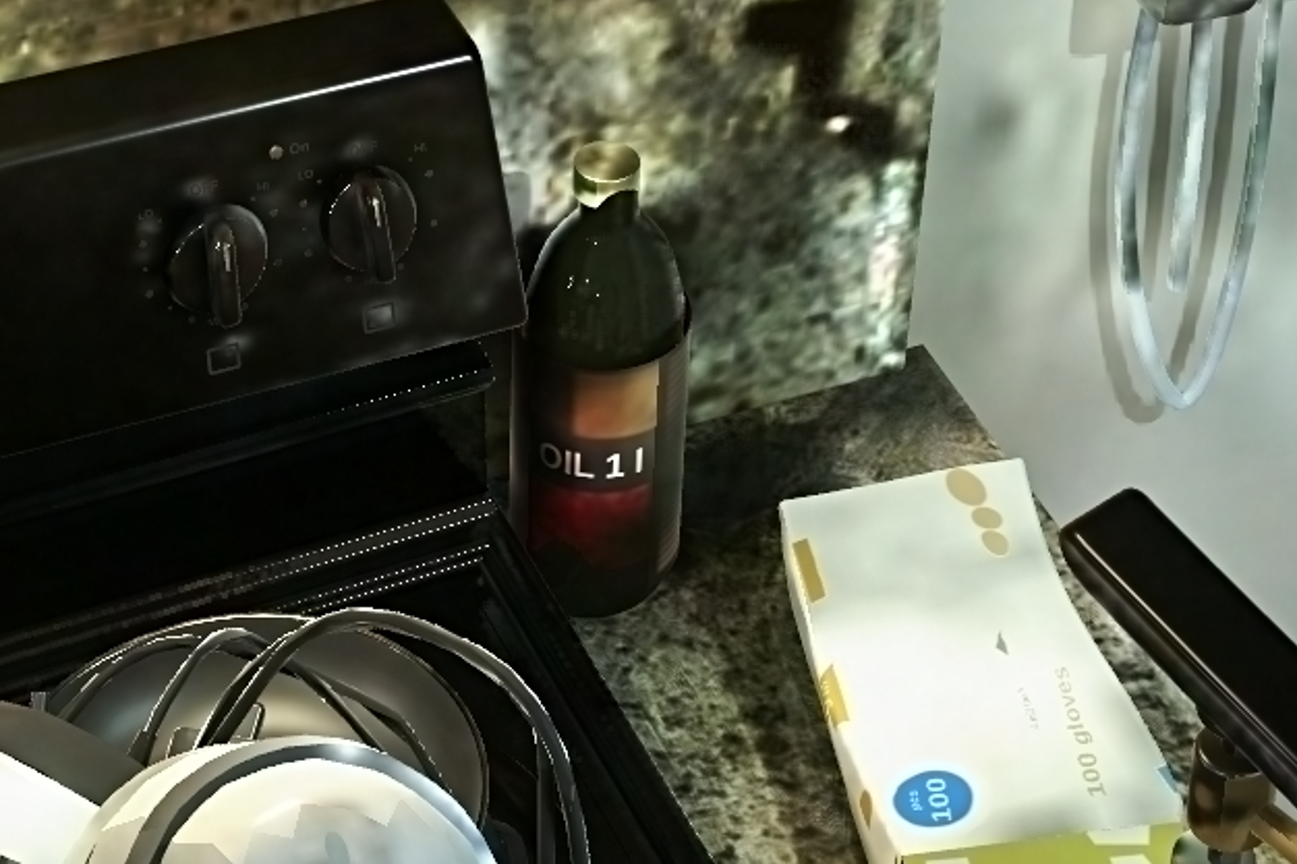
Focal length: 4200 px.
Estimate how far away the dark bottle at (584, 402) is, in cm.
201.5
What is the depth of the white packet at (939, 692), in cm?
209.3
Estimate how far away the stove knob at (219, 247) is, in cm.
186.3
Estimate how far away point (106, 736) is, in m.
1.845
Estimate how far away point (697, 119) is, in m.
2.051
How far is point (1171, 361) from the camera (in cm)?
239.2
